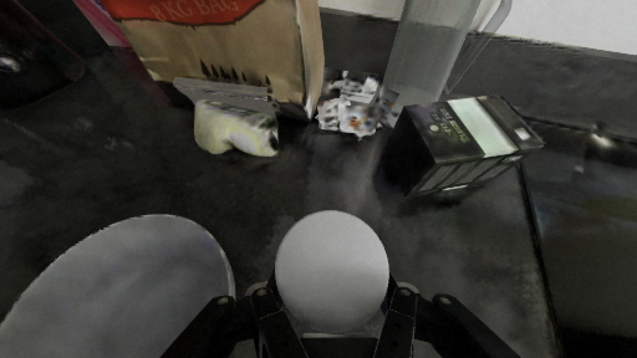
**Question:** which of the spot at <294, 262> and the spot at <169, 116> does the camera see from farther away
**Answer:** The spot at <169, 116>.

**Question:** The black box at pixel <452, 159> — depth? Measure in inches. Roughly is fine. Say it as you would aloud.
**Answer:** Nine inches.

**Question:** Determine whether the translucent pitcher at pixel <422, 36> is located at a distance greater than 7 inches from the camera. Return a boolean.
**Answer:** True

